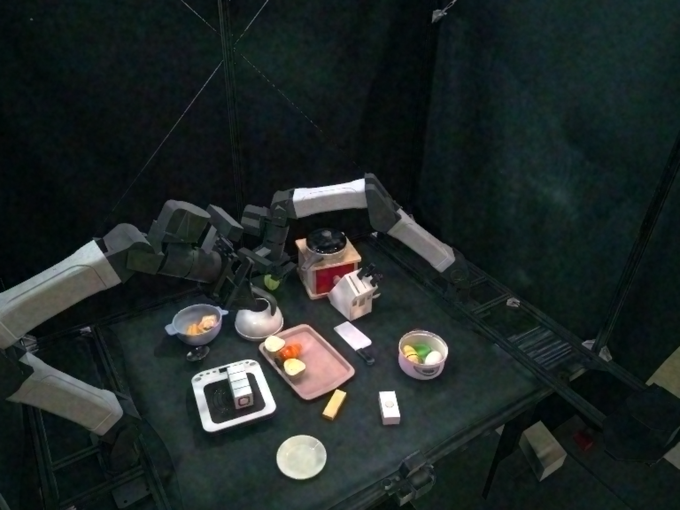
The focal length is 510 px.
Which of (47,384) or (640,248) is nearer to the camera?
(47,384)

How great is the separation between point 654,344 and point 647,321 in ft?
0.203

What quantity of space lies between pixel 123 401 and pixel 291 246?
0.735m

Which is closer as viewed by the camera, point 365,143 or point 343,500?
point 343,500

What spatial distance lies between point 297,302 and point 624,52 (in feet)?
3.157

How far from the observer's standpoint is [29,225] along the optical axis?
3.673 ft

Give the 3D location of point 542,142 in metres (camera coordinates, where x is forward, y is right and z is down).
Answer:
(1.330, 0.525, -0.293)

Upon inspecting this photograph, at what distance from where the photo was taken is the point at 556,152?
131.6cm

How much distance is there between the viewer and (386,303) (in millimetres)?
1432

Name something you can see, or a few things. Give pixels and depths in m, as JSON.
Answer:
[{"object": "toy black lid", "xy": [320, 237], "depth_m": 1.407}, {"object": "toy cleaver", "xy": [352, 336], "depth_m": 1.312}, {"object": "toy cooker", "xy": [215, 381], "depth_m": 1.135}, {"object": "toy pot", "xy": [418, 335], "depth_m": 1.256}, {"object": "toy knife block", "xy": [352, 294], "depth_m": 1.302}]

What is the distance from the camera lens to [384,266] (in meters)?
1.582

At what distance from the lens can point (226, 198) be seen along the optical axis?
136.1 cm

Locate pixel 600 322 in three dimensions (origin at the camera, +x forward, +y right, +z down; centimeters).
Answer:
(128.5, 65.4, 17.0)

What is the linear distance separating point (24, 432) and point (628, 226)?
53.33 inches

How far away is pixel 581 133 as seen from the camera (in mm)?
1172

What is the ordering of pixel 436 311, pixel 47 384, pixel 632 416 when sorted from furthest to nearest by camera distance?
1. pixel 436 311
2. pixel 632 416
3. pixel 47 384

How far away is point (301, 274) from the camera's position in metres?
1.514

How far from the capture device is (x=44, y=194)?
1.106 m
